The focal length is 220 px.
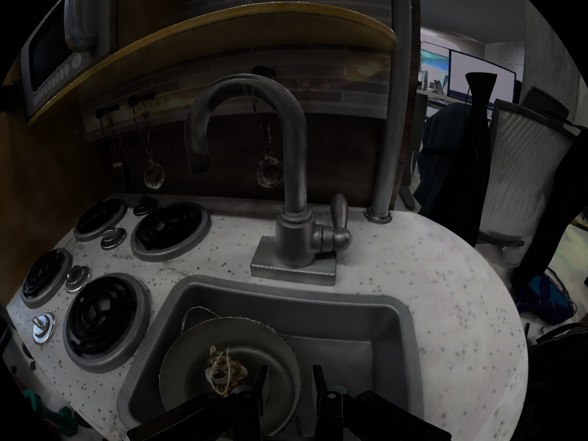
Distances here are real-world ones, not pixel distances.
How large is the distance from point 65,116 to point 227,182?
0.397 meters

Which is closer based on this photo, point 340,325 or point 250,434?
point 250,434

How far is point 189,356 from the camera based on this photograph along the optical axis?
187mm

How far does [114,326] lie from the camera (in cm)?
15.1

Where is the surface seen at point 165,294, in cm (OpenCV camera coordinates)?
(-14.2, 8.2, 20.8)

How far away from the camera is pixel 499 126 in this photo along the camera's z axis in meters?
0.373

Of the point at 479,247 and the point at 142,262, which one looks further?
the point at 479,247

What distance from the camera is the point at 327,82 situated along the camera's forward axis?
0.225 meters

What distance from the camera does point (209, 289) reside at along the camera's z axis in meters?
0.223

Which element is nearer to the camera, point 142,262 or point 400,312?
point 400,312

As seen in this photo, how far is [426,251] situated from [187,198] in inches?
15.79

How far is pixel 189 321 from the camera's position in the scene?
0.215 meters

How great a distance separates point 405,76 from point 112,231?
461 millimetres

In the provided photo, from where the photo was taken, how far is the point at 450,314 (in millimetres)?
180

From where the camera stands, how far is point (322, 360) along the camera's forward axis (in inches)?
8.45

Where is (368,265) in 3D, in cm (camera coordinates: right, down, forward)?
(8.7, 5.2, 24.6)

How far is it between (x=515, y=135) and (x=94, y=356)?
926 mm
